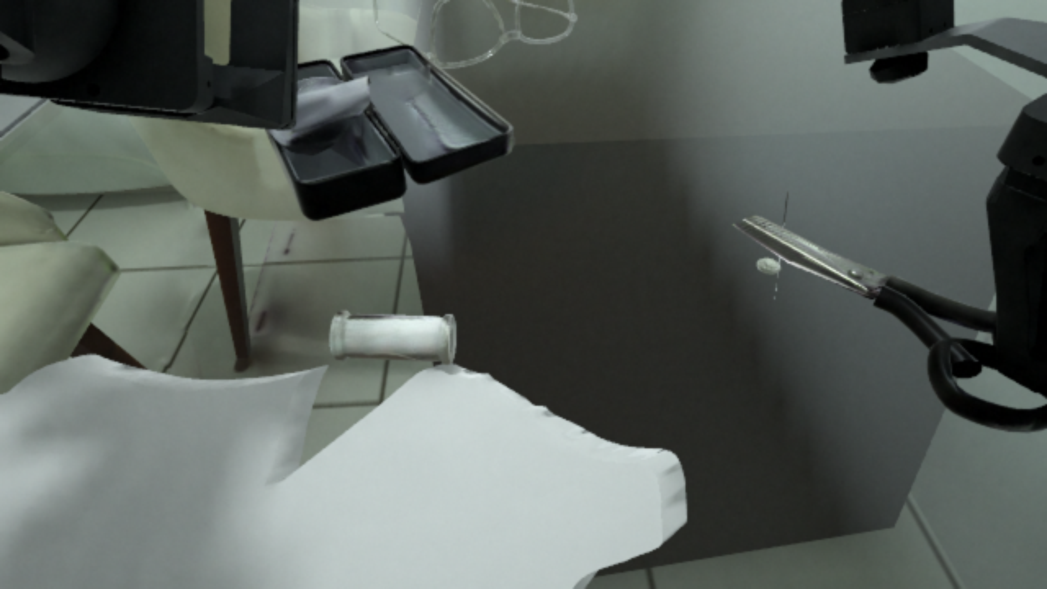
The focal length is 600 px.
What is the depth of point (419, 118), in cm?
40.0
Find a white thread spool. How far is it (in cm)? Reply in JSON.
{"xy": [344, 346], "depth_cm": 24.8}
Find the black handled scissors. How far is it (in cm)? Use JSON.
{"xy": [861, 282], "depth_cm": 25.1}
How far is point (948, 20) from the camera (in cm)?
20.0
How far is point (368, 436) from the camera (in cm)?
22.3
